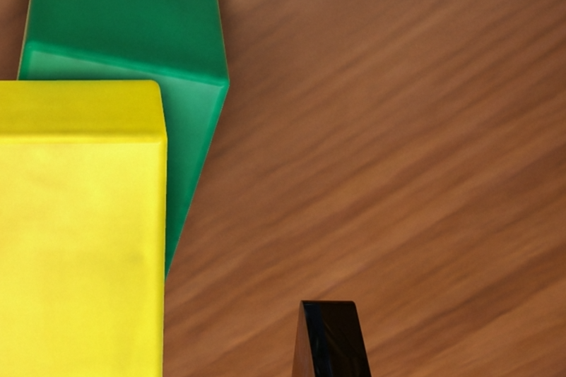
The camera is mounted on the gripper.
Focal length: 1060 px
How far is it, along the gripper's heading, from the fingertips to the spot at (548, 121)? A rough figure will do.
Approximately 5 centimeters.
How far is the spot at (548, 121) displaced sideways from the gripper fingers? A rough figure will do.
8 centimeters to the right, more or less.
